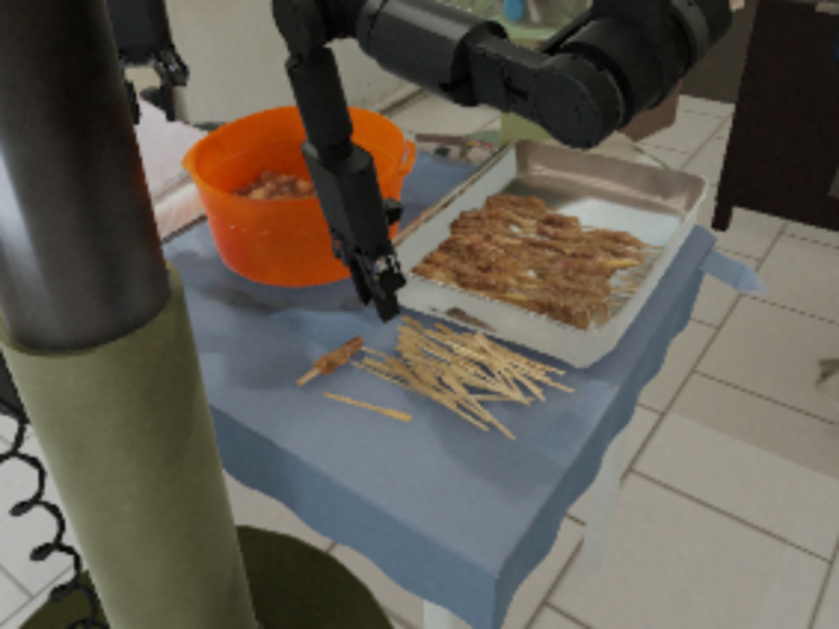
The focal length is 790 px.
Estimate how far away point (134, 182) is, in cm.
59.8
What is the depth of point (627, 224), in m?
1.146
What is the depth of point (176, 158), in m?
1.286
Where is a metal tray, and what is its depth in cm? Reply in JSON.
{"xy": [656, 215], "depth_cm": 116.1}
